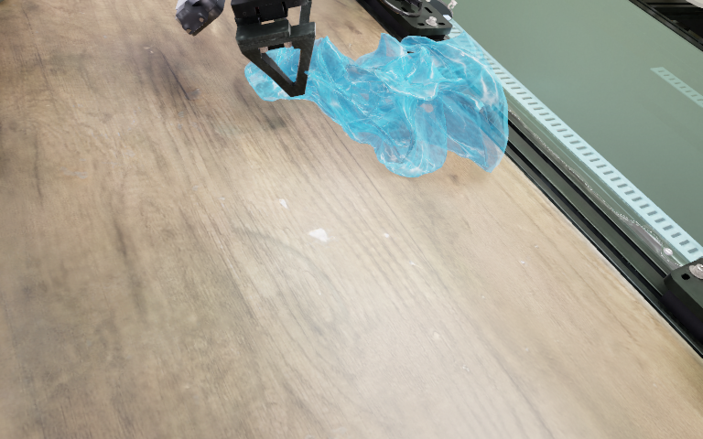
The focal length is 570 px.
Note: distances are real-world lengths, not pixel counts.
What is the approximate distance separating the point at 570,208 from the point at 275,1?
1.169 feet

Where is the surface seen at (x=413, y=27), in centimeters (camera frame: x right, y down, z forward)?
(7.8, -24.3, 72.4)

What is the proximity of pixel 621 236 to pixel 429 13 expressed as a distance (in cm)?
38.9

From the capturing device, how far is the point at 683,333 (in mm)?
497

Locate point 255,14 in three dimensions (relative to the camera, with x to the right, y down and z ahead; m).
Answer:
(-0.082, -0.176, 0.489)

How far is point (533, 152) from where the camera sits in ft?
2.09

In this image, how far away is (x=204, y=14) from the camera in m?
0.52

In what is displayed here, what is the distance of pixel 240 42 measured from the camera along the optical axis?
0.48 m

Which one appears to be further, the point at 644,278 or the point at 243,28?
the point at 644,278

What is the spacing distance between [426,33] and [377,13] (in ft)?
0.29

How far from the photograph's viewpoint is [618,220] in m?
0.59

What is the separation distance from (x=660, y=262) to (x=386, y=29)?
1.420ft

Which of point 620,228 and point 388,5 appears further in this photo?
point 388,5

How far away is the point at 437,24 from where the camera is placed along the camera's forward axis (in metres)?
0.75

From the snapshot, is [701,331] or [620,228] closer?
[701,331]

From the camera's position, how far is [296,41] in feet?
1.60

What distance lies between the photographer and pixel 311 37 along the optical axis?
48.4 centimetres
